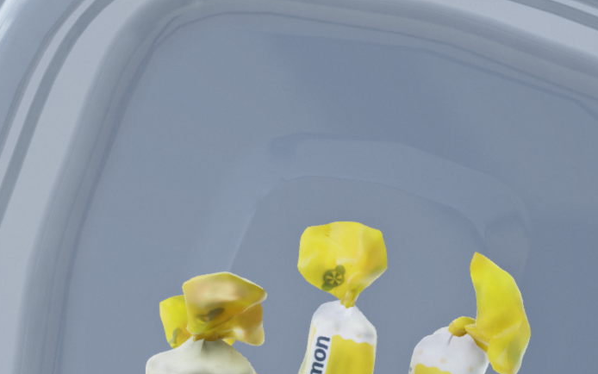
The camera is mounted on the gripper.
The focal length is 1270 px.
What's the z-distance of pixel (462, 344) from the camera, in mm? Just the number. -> 256
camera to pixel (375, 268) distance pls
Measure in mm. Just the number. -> 253
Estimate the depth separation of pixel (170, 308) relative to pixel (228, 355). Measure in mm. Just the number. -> 57
